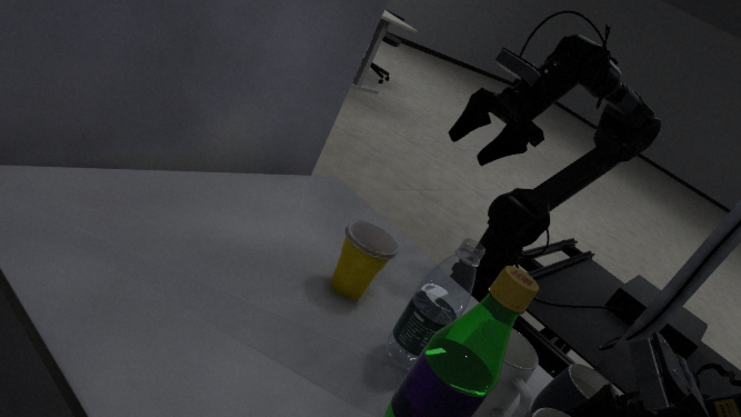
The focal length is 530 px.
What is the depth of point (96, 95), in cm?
64.5
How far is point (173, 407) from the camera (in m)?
0.444
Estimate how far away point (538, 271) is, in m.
1.279
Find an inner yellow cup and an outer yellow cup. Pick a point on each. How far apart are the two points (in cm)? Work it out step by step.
Inner yellow cup: at (379, 246), depth ≈ 72.2 cm
Outer yellow cup: at (354, 260), depth ≈ 66.9 cm
Offset in the image plane ≈ 3.4 cm
Depth offset = 72.2 - 66.9 = 5.3 cm
Distance = √(offset in the image plane² + depth offset²) = √(3.4² + 5.3²) = 6.3 cm
